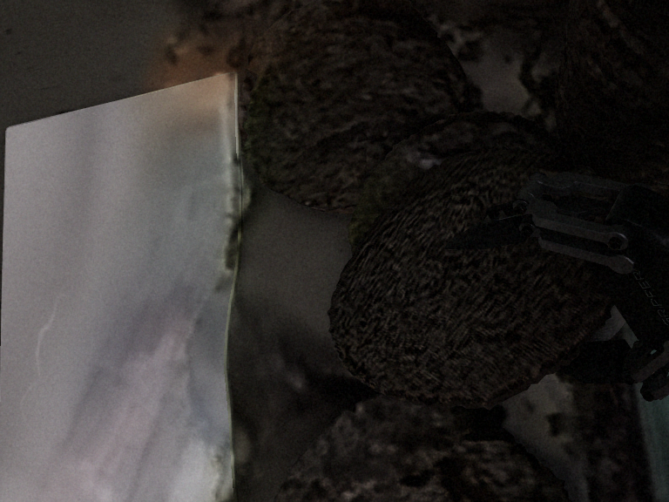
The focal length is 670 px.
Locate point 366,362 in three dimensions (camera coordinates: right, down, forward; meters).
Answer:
(0.021, 0.073, 0.444)

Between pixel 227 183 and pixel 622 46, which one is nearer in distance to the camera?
pixel 622 46

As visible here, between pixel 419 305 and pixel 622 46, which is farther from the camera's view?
pixel 419 305

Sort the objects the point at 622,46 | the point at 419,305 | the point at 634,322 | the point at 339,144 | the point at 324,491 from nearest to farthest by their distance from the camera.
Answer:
the point at 634,322 → the point at 622,46 → the point at 419,305 → the point at 324,491 → the point at 339,144

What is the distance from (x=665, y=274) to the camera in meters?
0.29

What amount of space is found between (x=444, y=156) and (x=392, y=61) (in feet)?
0.36

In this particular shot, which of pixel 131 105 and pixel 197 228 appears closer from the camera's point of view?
pixel 197 228

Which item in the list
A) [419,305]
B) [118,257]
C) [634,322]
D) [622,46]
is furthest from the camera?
[118,257]

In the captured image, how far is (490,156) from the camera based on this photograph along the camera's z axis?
1.648ft

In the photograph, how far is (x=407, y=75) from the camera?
58.8cm

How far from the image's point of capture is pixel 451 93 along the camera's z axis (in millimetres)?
575

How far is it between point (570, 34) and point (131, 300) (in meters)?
0.42

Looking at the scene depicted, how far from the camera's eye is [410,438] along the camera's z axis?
484 mm

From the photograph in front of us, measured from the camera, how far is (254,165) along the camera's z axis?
0.59 metres

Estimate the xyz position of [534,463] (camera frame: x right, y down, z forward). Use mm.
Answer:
(137, 146, 463)

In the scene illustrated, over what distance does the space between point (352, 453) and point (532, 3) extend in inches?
16.24

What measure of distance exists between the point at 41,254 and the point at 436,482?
1.384 ft

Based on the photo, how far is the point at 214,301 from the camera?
1.949 ft

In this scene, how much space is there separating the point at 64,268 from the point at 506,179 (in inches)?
16.26

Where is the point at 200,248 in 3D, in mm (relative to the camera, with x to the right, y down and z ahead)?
(-121, -2, 609)

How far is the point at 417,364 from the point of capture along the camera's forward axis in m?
0.42

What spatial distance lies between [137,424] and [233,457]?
0.09m

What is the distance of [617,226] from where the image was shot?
11.31 inches
